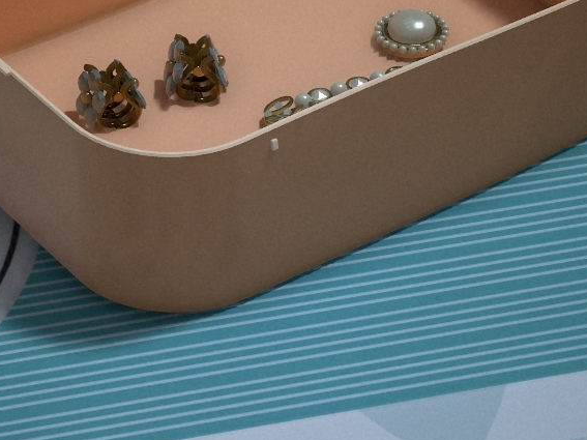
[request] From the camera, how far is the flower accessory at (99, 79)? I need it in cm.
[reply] ~83.9 cm.
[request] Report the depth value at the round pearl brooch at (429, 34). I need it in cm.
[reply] ~87.1 cm.
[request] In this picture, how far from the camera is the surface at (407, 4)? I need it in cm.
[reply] ~89.2 cm.
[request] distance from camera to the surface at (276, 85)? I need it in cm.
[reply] ~86.1 cm.
